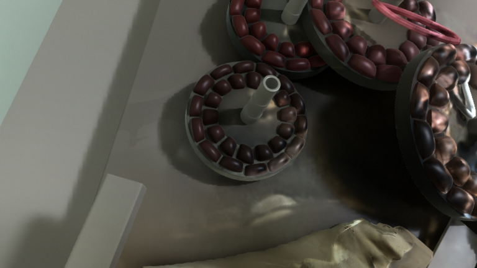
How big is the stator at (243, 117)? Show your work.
Real span: about 11.7 cm
Opposite edges: (211, 69), (280, 171)
Apparent span = sqrt((280 - 211)^2 + (171 - 69)^2) = 123 px
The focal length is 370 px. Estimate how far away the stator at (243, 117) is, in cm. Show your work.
Distance from the camera = focal length * real span / apparent span = 370 * 11.7 / 123 = 35.2 cm
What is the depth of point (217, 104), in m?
0.34
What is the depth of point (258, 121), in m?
0.35
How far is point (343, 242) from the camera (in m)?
0.30
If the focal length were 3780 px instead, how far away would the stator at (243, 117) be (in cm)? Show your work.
Distance from the camera = focal length * real span / apparent span = 3780 * 11.7 / 123 = 359.6 cm
